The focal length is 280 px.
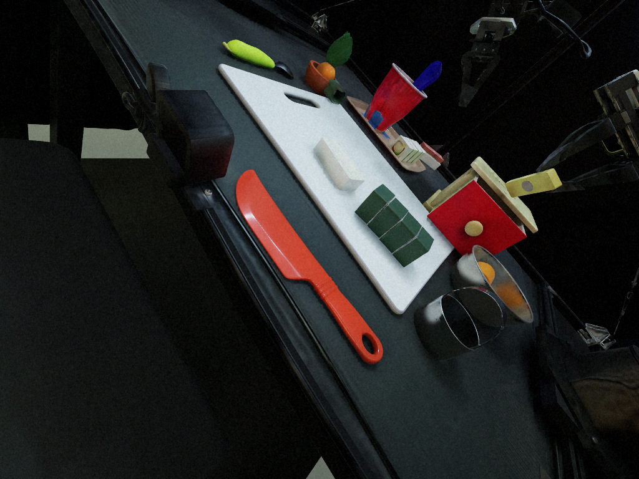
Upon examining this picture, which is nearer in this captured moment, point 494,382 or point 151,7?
point 494,382

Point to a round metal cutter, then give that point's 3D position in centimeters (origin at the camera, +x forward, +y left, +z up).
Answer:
(431, 324), at (26.8, -10.9, -8.3)

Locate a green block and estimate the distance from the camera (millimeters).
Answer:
(370, 212), 317 millimeters

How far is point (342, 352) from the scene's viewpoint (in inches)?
8.19

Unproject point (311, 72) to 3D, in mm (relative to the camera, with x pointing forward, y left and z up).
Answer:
(503, 15, 306)

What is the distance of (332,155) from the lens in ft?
1.108

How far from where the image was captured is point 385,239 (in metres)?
0.320

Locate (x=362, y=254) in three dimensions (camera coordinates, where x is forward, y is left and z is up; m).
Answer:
(0.287, -0.045, -0.015)

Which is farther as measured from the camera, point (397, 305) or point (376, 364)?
point (397, 305)

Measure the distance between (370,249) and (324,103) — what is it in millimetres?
322

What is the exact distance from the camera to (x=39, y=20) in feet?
1.786

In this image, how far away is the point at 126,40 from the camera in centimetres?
26.7

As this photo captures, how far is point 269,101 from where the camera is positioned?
36.2cm

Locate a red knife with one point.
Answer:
(258, 206)

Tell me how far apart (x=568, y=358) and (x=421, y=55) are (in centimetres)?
78.3

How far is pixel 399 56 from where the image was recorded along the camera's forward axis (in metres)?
0.800

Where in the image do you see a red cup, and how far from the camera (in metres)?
(395, 88), 0.553 metres

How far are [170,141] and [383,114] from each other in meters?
0.502

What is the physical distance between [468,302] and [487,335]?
52 millimetres

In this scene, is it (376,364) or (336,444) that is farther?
(376,364)

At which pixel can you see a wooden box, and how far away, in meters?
(473,218), 0.435 meters

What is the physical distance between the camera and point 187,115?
0.179m
